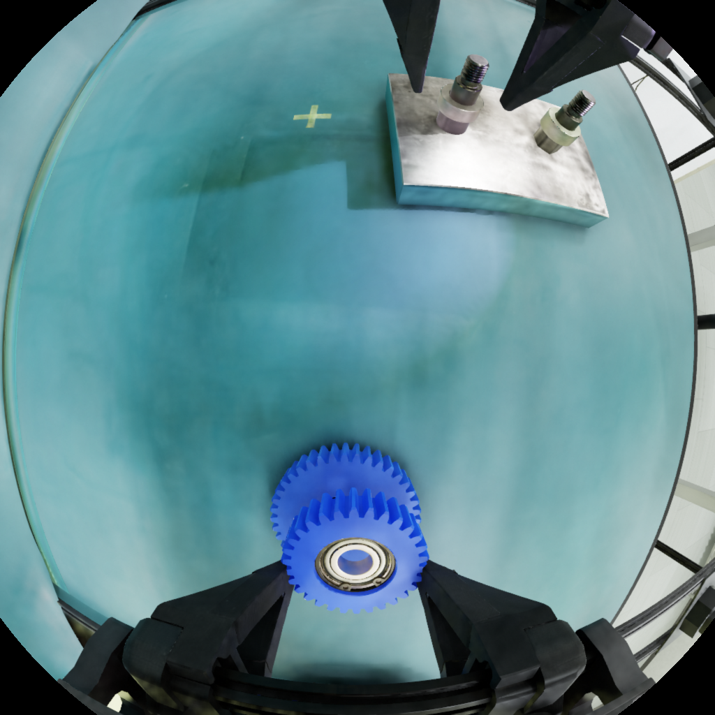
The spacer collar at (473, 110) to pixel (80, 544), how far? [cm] Approximately 46.0 centimetres.
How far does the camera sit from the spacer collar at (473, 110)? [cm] Estimated at 11.6 centimetres.
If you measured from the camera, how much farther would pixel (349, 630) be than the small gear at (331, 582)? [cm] Close to 5.9 centimetres.
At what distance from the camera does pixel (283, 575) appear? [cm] 10.2 centimetres from the camera.
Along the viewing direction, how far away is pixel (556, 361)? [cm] Estimated at 16.9 centimetres.
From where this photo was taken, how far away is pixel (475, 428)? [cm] It's roughly 16.9 centimetres from the lens.
